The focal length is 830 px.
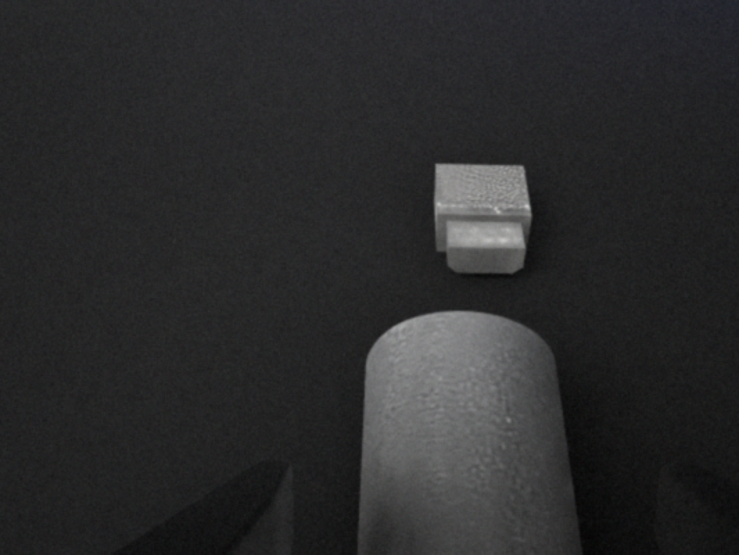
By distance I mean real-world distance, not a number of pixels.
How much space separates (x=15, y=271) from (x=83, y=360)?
0.111 ft

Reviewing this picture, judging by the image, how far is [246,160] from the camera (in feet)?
0.72

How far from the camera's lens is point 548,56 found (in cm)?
25.1

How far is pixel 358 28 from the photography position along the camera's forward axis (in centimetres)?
26.3

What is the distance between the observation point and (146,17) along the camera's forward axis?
0.27 meters

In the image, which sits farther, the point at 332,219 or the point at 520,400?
the point at 332,219

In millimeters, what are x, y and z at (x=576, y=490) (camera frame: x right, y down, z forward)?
(38, 39, 152)

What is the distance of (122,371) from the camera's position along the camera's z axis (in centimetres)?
17.3

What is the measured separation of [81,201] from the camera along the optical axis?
0.685 ft

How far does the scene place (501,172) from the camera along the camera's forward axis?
0.639 feet

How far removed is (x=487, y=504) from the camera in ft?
0.38

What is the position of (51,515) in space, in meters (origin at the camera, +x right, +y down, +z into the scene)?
(-0.057, 0.043, 0.151)

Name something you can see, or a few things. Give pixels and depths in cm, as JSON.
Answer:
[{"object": "rectangular plug", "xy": [490, 200], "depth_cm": 18.8}]

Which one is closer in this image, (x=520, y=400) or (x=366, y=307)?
(x=520, y=400)

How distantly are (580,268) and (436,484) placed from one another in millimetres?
88

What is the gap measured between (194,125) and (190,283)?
60mm

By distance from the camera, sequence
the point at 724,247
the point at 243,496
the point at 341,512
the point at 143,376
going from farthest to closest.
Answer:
the point at 724,247
the point at 143,376
the point at 341,512
the point at 243,496

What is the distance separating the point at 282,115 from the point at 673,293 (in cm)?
11.4
